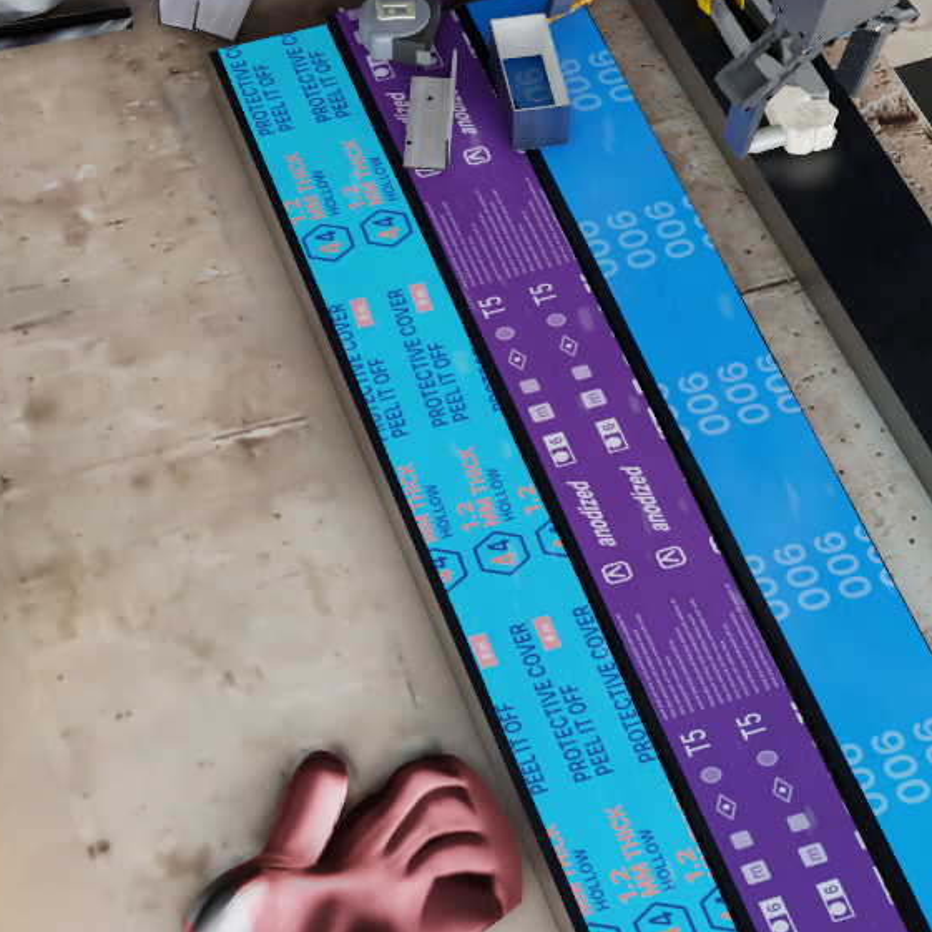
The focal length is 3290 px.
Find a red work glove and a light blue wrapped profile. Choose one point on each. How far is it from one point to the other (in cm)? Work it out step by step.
Red work glove: at (303, 921), depth ≈ 203.7 cm
Light blue wrapped profile: at (555, 791), depth ≈ 207.4 cm
Gap in the image plane ≈ 17.4 cm
Depth gap = 207.4 - 203.7 = 3.7 cm
Distance = √(gap in the image plane² + depth gap²) = √(17.4² + 3.7²) = 17.8 cm
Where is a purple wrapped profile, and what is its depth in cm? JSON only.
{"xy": [525, 338], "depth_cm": 230.9}
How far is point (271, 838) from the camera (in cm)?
209.4
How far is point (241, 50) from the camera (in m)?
2.478
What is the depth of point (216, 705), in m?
2.157
